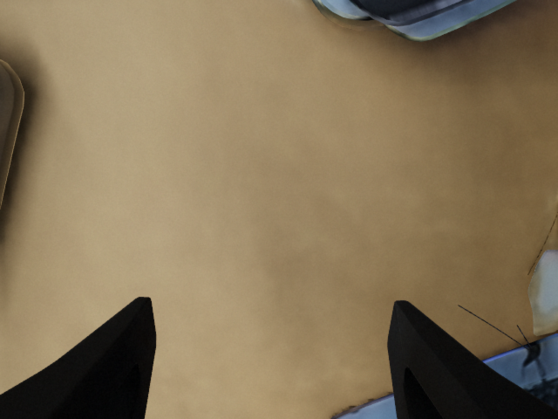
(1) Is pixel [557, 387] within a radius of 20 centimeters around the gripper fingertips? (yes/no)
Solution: yes
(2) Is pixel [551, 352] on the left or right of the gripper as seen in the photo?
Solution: right
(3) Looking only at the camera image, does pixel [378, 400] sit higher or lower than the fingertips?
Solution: lower
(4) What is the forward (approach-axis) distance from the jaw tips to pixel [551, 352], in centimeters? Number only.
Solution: 4.8
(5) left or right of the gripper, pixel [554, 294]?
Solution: right
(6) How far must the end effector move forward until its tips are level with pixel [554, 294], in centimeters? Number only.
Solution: 5.5
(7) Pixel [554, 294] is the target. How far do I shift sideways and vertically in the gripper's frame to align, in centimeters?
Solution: 10.3 right, 4.0 down
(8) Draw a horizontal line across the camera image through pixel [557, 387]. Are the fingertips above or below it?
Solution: above
